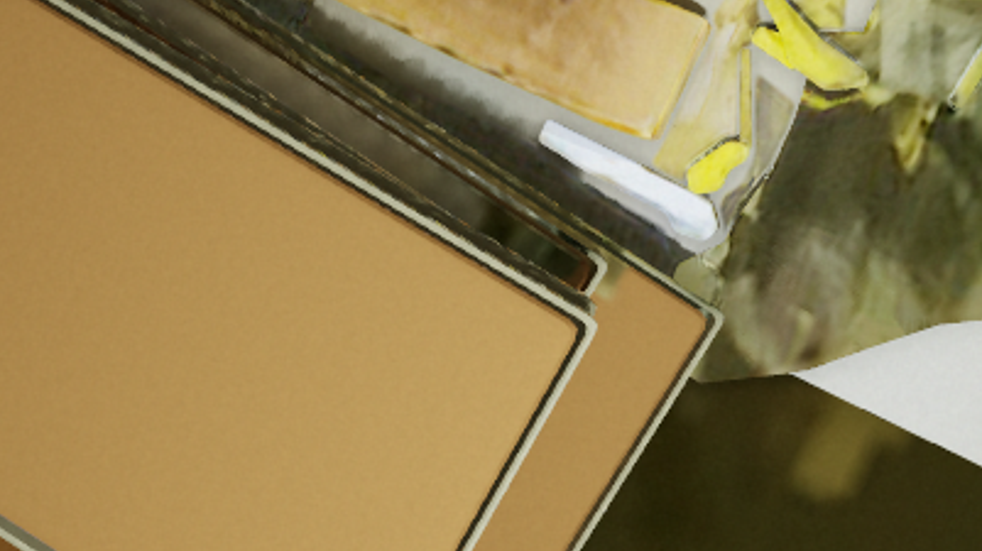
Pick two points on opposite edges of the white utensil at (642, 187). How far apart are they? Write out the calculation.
True size ≈ 14.5 cm
Opposite edges: (541, 131), (717, 228)
Apparent size = √((717 − 541)² + (228 − 131)²) = 201 px
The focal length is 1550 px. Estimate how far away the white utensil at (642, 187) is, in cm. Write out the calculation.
Distance = focal length × true size / apparent size = 1550 × 14.5 / 201 = 111.8 cm
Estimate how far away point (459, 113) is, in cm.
113.2
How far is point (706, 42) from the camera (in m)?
1.12
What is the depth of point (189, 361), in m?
0.86
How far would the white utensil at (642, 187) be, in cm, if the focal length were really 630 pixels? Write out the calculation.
Distance = focal length × true size / apparent size = 630 × 14.5 / 201 = 45.4 cm
